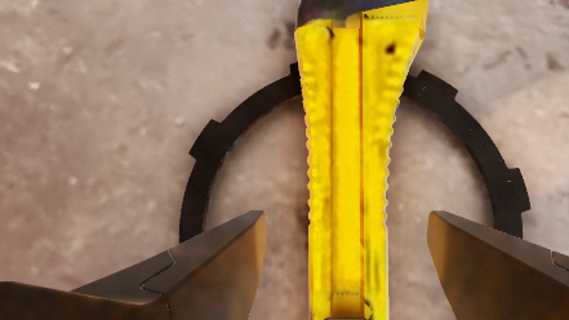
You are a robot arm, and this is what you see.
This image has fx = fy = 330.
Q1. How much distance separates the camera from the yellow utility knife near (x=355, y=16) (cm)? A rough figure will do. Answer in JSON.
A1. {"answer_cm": 10}

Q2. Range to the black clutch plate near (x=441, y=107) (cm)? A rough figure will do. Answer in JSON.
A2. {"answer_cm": 11}

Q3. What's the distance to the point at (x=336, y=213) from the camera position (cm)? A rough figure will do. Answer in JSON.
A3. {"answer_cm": 10}

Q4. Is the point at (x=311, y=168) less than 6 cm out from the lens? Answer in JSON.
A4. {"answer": false}

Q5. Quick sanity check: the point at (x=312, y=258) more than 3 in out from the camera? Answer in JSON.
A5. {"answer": true}

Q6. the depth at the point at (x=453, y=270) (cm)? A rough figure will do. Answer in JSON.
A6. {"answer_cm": 8}

